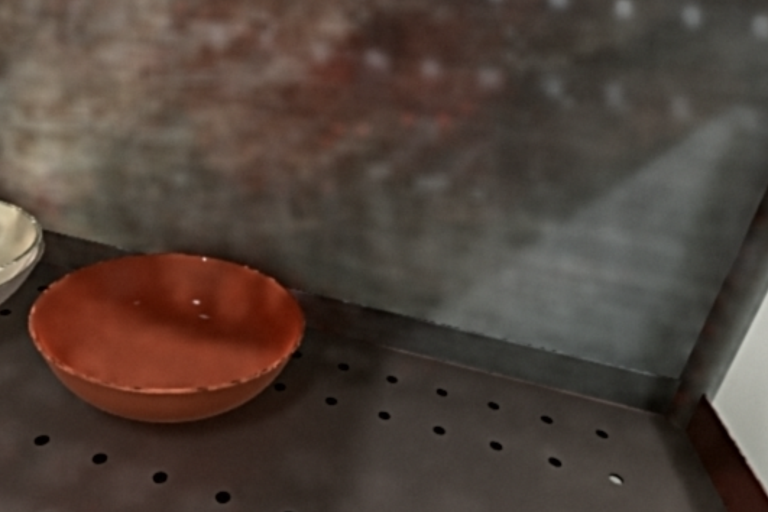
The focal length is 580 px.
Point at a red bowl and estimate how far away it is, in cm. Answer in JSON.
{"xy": [138, 329], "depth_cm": 42.3}
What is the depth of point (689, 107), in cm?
35.5
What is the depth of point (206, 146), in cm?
44.5
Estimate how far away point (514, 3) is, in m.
0.359
